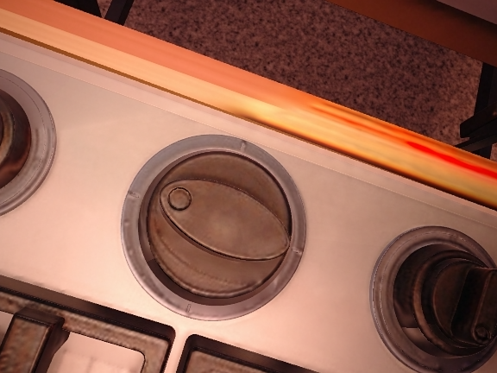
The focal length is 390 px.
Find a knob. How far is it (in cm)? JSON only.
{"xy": [225, 197], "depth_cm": 10.6}
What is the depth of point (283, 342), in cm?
12.2
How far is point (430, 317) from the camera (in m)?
0.118
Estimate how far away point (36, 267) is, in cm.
11.5
